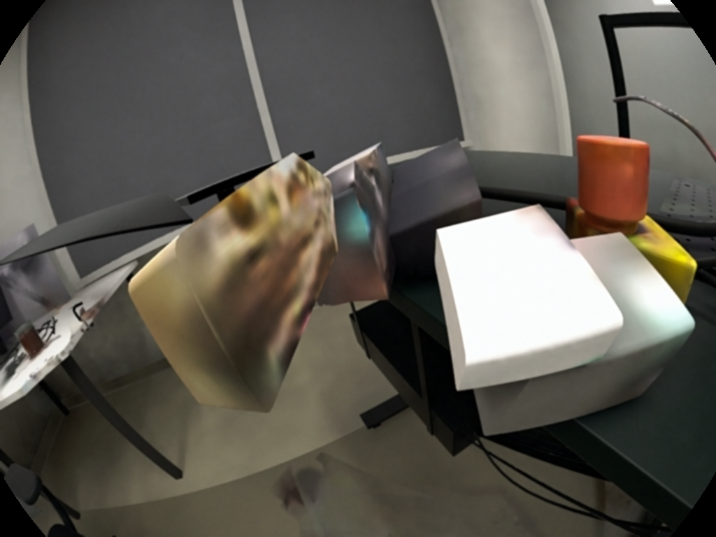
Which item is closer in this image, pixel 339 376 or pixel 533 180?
pixel 533 180

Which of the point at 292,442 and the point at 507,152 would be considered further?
the point at 292,442

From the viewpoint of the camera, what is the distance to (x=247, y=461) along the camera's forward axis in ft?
2.898

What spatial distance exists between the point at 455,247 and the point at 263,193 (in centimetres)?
5.9

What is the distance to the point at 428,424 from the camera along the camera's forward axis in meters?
0.495

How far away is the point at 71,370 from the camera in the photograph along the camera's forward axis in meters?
0.517

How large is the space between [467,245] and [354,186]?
7.4 centimetres

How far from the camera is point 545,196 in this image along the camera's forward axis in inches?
7.41

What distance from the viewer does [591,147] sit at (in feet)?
0.298

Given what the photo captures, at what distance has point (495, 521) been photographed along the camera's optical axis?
518mm

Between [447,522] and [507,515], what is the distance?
0.181 m

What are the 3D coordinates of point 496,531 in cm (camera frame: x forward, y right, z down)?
(48.8, 39.4, 74.6)

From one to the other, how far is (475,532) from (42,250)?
1428mm

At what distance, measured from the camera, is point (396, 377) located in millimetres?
590

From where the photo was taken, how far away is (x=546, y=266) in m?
0.066

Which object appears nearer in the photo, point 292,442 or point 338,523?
point 338,523

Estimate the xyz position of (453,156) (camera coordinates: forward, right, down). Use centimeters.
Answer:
(18.8, 7.0, -8.2)
